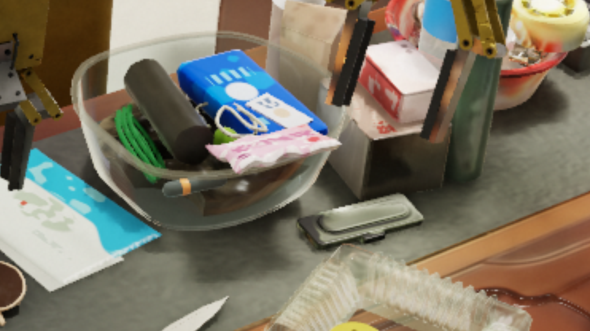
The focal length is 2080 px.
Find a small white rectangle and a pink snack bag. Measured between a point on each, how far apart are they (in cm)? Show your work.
Small white rectangle: pixel (279, 109), depth ≈ 177.6 cm
Pink snack bag: pixel (302, 145), depth ≈ 169.4 cm
Offset in the image plane ≈ 3.2 cm
Depth offset = 177.6 - 169.4 = 8.2 cm
Total distance = √(offset in the image plane² + depth offset²) = √(3.2² + 8.2²) = 8.8 cm
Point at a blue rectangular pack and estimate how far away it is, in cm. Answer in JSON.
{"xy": [213, 73], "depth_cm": 182.0}
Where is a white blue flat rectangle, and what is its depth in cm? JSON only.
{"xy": [64, 245], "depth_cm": 170.4}
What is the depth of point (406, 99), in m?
1.78
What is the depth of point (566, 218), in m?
1.81
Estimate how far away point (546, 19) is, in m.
1.91
